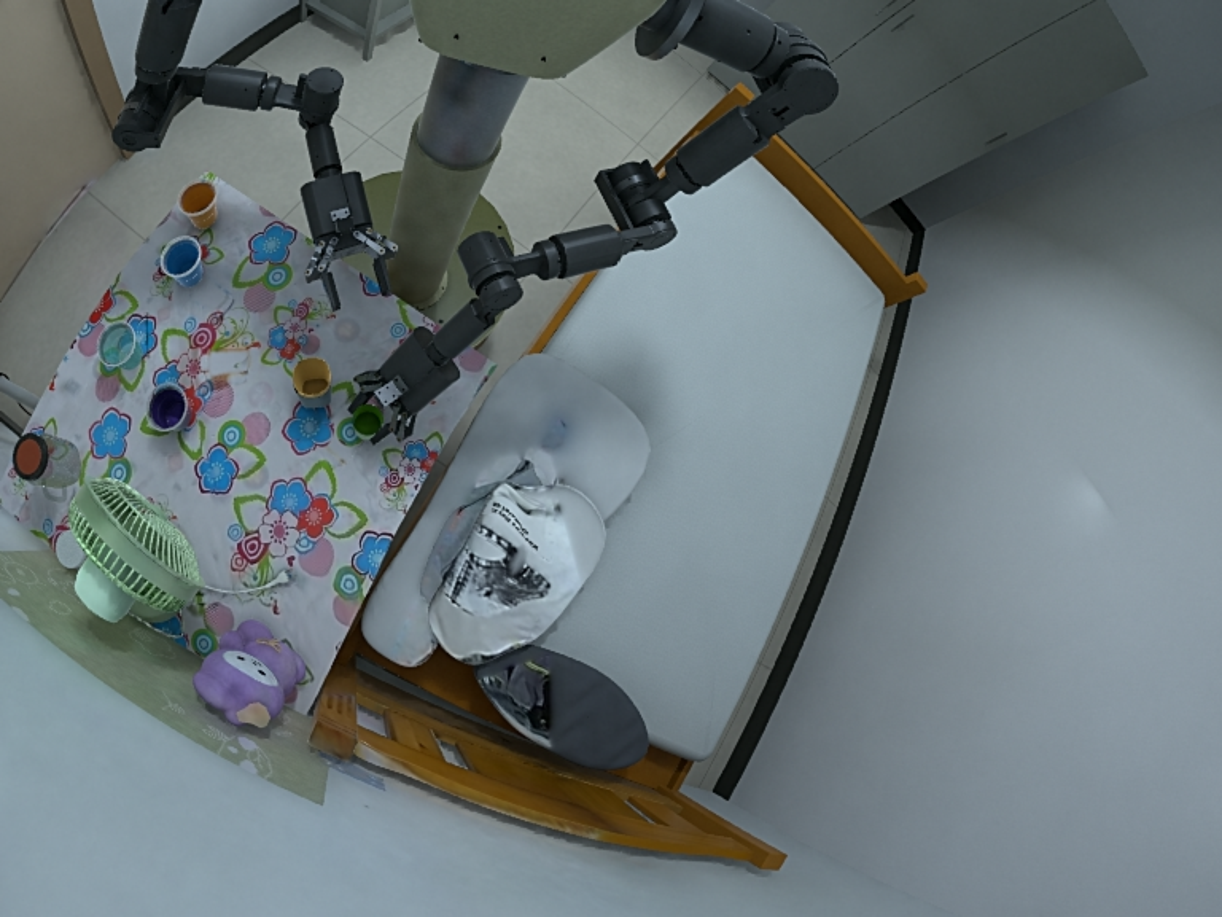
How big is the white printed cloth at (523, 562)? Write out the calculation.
True span ~ 42.5 cm
Endpoints: (469, 663), (566, 485)
Span in the image = sqrt((566 - 469)**2 + (663 - 485)**2) = 203 px
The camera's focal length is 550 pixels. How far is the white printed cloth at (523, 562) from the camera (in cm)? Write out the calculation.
Depth = focal length * true span / span in the image = 550 * 42.5 / 203 = 115.1 cm
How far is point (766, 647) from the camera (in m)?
2.123
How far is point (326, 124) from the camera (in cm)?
67.2
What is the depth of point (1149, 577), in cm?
100.9
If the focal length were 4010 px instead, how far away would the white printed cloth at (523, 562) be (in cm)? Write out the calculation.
Depth = focal length * true span / span in the image = 4010 * 42.5 / 203 = 839.5 cm
